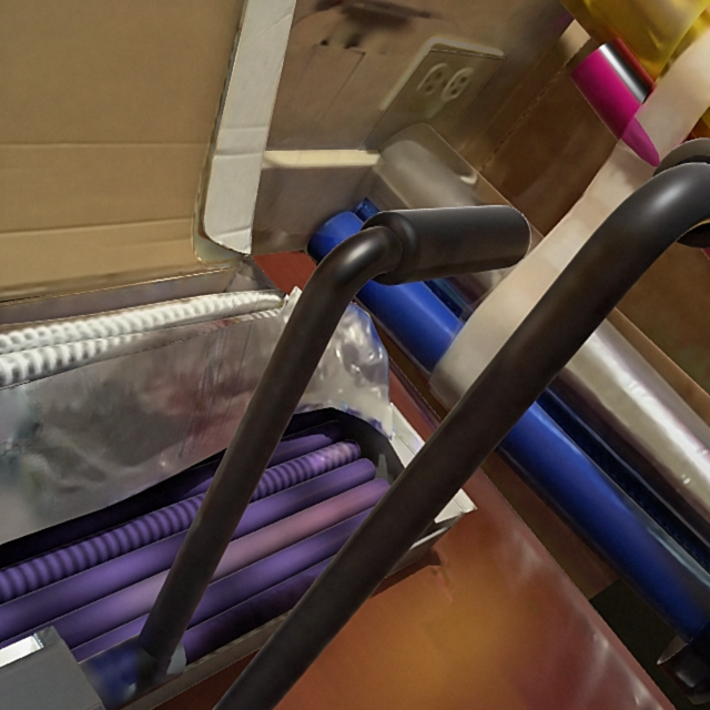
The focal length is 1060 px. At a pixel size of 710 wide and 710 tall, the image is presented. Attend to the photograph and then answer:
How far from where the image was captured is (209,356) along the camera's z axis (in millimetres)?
550

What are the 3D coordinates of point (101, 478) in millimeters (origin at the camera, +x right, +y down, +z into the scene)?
(-109, 53, 459)

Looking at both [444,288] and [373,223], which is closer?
[373,223]

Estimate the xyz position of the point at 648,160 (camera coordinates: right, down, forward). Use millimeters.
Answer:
(203, -135, 734)

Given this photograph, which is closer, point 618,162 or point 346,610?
point 346,610

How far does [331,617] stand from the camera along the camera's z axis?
275 mm

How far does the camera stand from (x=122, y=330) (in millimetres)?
542

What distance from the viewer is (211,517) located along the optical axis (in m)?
0.340

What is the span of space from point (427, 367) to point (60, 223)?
370mm

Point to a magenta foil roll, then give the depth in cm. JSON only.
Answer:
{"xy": [614, 63], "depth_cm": 73.1}

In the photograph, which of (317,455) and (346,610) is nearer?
(346,610)

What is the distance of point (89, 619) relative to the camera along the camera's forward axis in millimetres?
439

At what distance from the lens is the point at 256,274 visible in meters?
0.651

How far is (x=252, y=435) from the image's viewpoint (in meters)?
0.325

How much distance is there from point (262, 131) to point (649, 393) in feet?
1.139

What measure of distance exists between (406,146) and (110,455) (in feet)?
1.521

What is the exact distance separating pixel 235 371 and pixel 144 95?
0.151 metres

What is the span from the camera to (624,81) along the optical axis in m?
0.729
